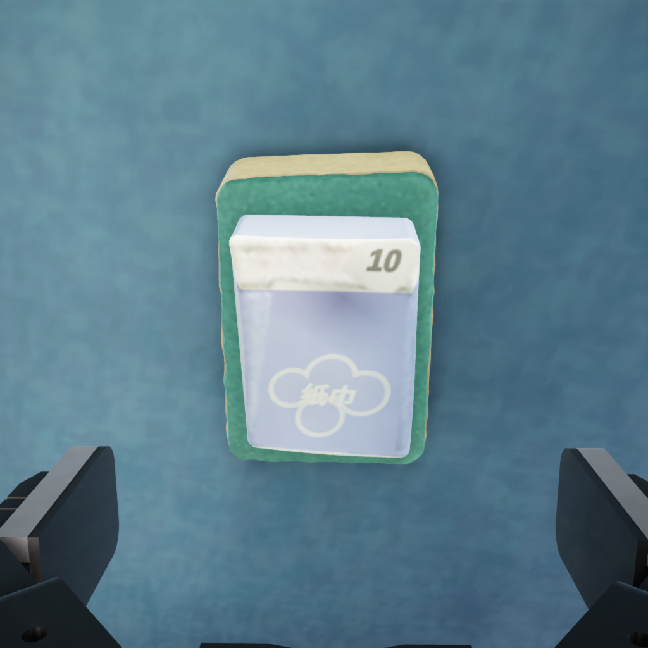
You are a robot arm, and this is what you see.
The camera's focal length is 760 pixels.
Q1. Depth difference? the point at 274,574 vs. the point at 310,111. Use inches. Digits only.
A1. 3.3

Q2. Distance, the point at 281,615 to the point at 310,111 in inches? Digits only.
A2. 8.6

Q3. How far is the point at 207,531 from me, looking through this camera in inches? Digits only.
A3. 12.5

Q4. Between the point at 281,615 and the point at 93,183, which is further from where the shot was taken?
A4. point at 281,615

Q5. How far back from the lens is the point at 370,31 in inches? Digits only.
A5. 9.2

